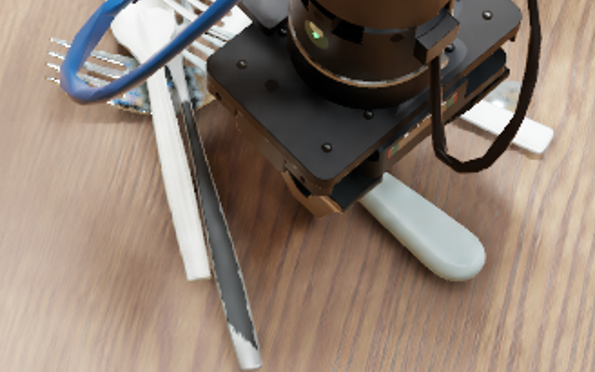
In this image, the depth of the point at (x=48, y=68) is roughly forty-eight inches.
From the viewpoint of this photo, the point at (x=155, y=205) is forty-seven inches away.
The distance from the camera to the point at (x=173, y=149) is forty-seven inches.
